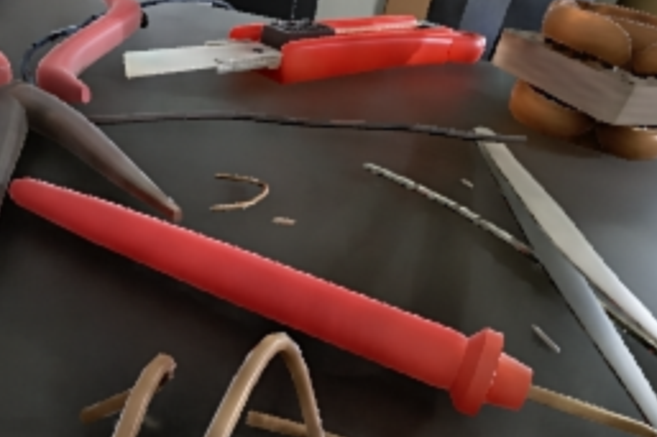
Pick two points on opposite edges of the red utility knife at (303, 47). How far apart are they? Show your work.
Physical span ≈ 2.3 cm
Opposite edges: (302, 20), (305, 81)
Span in the image = √((305 - 302)² + (81 - 20)²) = 61 px
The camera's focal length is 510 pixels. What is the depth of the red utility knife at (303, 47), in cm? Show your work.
Depth = focal length × physical span / span in the image = 510 × 2.3 / 61 = 19.2 cm
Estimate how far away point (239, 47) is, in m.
0.184
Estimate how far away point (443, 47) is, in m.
0.247
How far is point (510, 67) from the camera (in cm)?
20.8
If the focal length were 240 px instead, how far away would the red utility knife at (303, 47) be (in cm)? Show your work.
Depth = focal length × physical span / span in the image = 240 × 2.3 / 61 = 9.0 cm
